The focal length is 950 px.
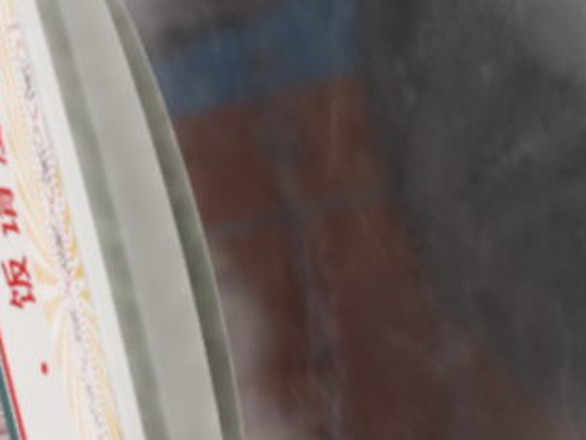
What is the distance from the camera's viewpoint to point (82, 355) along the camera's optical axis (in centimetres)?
14.6

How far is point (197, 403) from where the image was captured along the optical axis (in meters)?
0.07

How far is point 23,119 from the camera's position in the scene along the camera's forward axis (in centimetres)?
15.0

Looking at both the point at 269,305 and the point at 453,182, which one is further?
the point at 269,305

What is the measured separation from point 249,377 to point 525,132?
13.5 cm

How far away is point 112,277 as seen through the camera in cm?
5.7

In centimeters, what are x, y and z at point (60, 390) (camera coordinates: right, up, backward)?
(-4.9, -3.6, -19.8)

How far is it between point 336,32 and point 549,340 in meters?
0.06

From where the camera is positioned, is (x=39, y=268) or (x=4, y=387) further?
(x=4, y=387)

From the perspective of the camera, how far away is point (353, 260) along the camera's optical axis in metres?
0.18

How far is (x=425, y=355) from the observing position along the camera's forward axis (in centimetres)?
17.1

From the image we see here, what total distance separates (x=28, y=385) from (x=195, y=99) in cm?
7.8

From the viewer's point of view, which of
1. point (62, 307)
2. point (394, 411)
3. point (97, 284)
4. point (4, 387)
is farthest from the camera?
point (4, 387)

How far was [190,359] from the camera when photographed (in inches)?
2.92

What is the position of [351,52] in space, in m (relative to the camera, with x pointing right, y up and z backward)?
(0.010, 0.029, -0.164)

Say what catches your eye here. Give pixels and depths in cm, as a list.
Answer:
- white plate (32, 103): 13.6 cm

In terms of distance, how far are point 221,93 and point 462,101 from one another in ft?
0.28

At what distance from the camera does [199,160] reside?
23.7 cm
